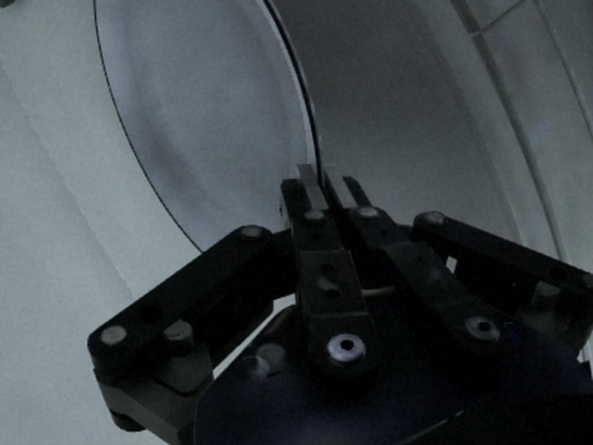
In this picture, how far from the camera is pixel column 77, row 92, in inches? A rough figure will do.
17 inches
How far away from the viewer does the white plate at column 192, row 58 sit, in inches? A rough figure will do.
8 inches
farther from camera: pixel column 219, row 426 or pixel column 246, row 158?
pixel column 246, row 158
